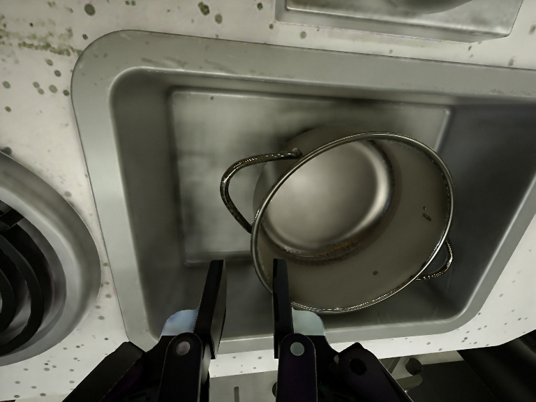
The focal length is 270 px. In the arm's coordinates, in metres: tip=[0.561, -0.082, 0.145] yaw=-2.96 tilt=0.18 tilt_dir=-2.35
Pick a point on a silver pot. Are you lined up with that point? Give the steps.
Silver pot: pixel (373, 240)
Where the gripper would land: (240, 201)
Offset right in the picture ≈ 0.112 m
Offset up in the picture ≈ -0.039 m
Picture right, in the arm's axes = (cos(yaw), sin(yaw)) = (cos(-2.96), sin(-2.96)) = (-0.984, -0.181)
Picture up, in the arm's axes = (-sin(yaw), cos(yaw)) = (0.181, -0.984)
Move = offset right × picture right + offset up × picture up = 0.112 × (-0.984, -0.181) + (-0.039) × (0.181, -0.984) = (-0.117, 0.018) m
New position = tip + move = (0.561, -0.082) + (-0.117, 0.018) = (0.444, -0.064) m
Length of the move = √((-0.117)² + 0.018²) = 0.118 m
Lined up (within 0.02 m)? 0.118 ≥ 0.02, so no
